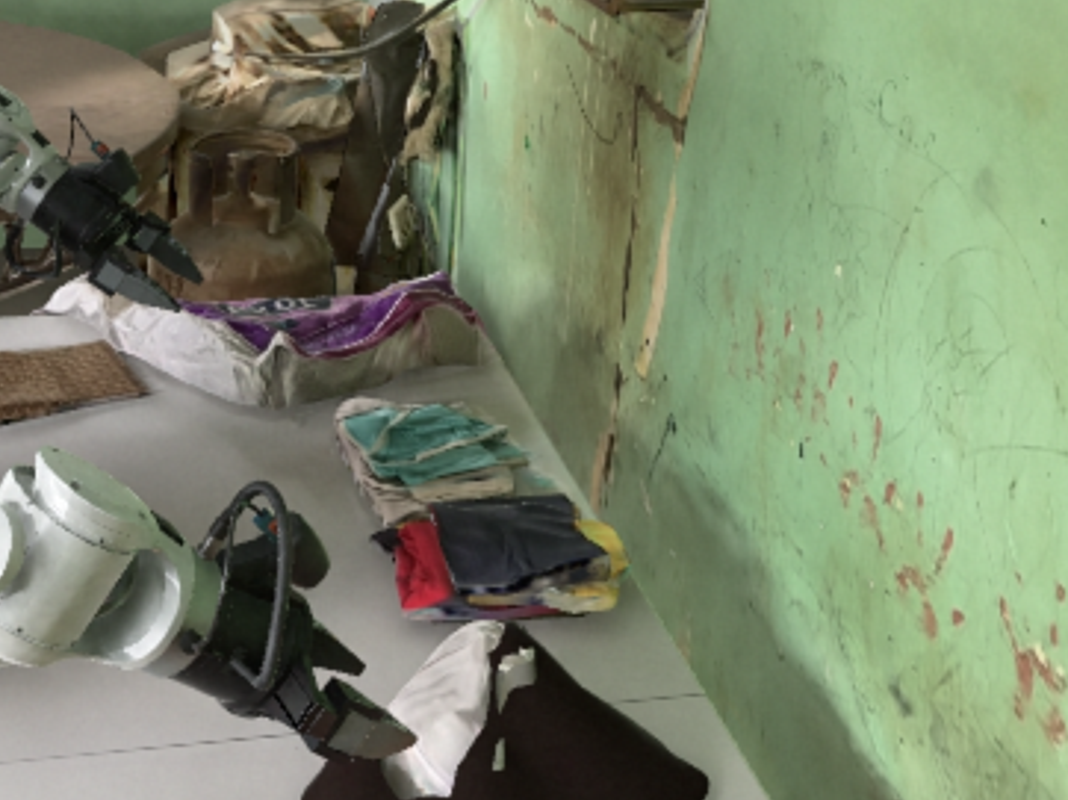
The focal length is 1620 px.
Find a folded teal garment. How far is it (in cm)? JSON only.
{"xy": [402, 453], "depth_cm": 166.2}
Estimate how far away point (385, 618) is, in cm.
143.9
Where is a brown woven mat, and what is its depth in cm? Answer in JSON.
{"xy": [16, 385], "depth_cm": 182.9}
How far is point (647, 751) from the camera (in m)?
1.237
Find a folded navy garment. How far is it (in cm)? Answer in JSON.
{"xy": [559, 553], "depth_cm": 143.4}
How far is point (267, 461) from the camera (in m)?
1.701
